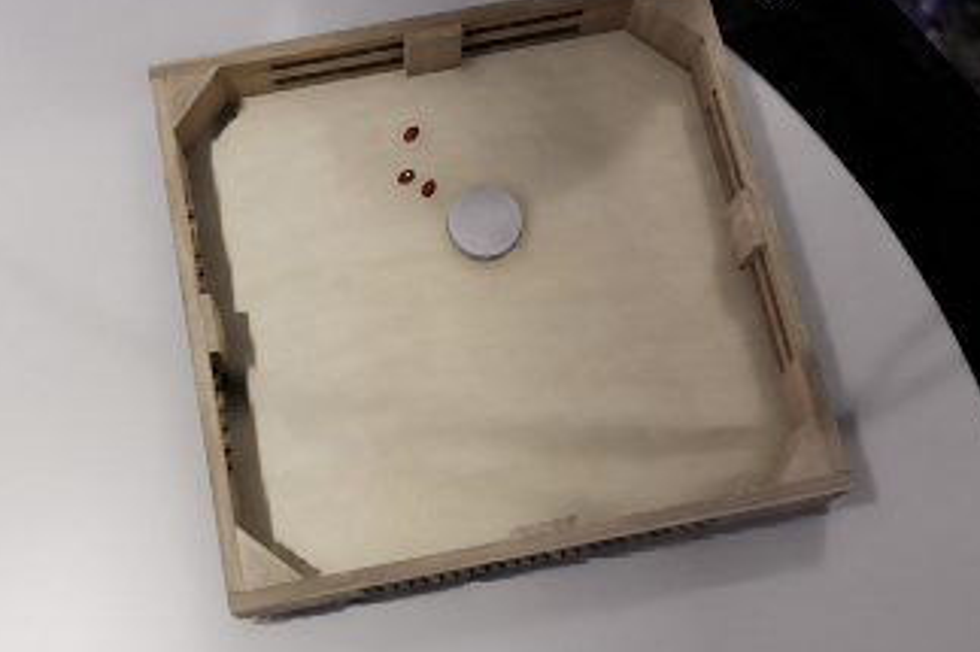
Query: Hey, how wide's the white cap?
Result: roughly 1.5 in
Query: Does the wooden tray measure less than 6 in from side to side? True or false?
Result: false
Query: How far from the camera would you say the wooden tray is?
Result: roughly 33.0 in
